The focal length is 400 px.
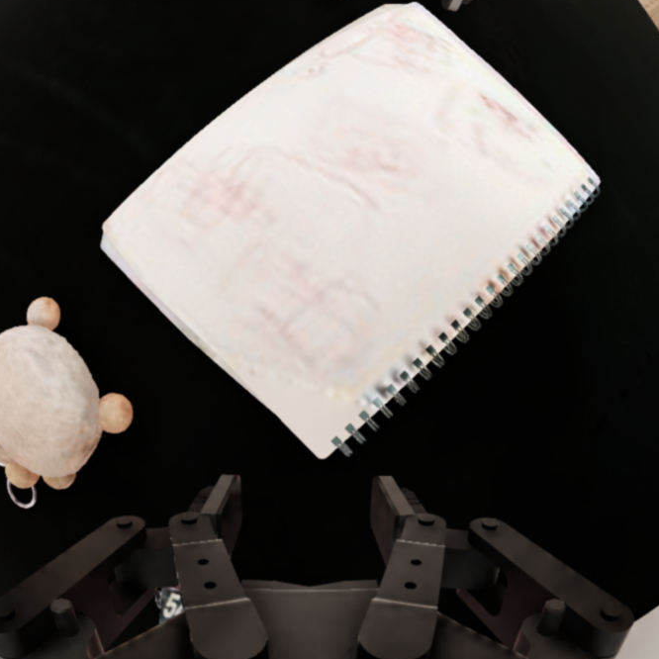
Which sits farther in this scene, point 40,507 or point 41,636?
point 40,507

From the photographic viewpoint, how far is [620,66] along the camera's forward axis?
19.2 centimetres

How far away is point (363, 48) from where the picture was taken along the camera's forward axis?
170 mm

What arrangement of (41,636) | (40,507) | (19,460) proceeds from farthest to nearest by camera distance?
(40,507)
(19,460)
(41,636)

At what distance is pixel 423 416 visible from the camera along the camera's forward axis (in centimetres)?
17.3

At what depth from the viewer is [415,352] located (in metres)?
0.165

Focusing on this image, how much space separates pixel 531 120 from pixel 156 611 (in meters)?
0.331

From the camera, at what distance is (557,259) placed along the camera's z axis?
0.592 feet

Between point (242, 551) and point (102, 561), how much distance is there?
0.355 feet

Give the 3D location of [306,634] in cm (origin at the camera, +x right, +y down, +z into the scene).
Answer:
(-0.4, 5.5, 5.7)

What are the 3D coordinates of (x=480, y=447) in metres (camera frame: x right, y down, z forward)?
(0.073, 0.055, 0.174)

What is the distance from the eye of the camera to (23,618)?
0.045 m

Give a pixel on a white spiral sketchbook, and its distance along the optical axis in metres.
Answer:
(447, 197), 0.169 metres

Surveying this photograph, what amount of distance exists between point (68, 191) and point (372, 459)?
0.664 feet

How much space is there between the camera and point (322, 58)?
169 millimetres

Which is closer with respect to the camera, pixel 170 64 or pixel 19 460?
pixel 19 460

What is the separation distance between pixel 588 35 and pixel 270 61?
0.752 feet

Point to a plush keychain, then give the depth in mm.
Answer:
[47, 420], 119 mm

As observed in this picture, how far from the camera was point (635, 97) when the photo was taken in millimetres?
192
